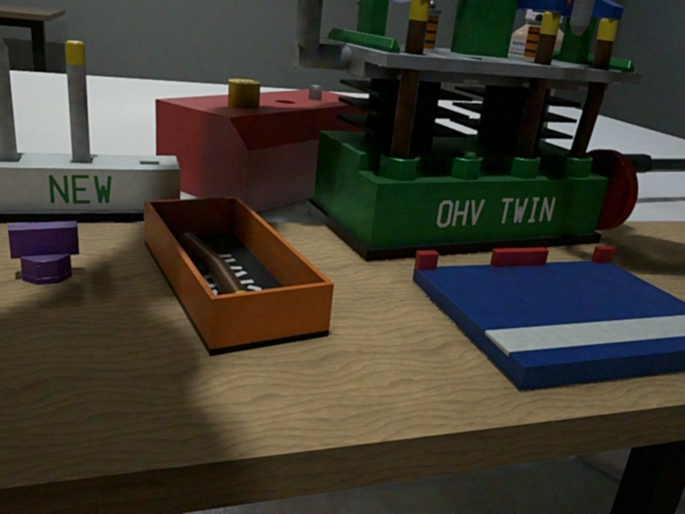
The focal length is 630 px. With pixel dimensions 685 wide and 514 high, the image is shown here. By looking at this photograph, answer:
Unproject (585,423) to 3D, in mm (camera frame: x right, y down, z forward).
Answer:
(108, 75, 279)

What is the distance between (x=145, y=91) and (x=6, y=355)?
0.793 meters

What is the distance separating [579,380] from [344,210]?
0.694 ft

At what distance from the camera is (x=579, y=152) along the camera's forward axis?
0.478 meters

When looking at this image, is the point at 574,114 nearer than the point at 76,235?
No

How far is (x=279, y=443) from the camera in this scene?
0.789 ft

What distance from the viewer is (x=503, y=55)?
46.0cm

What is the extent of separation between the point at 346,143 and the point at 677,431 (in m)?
0.275

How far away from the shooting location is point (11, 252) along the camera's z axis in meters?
0.338

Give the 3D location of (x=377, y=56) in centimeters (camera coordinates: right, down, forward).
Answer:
(2.2, -12.2, 38.2)

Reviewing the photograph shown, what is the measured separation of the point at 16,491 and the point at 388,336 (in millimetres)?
181

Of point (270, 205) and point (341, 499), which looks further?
point (341, 499)

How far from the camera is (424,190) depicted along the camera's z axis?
16.58 inches

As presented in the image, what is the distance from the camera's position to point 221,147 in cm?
48.4

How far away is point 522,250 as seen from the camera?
410 millimetres

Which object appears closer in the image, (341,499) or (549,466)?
(341,499)

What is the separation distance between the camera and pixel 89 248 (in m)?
0.396
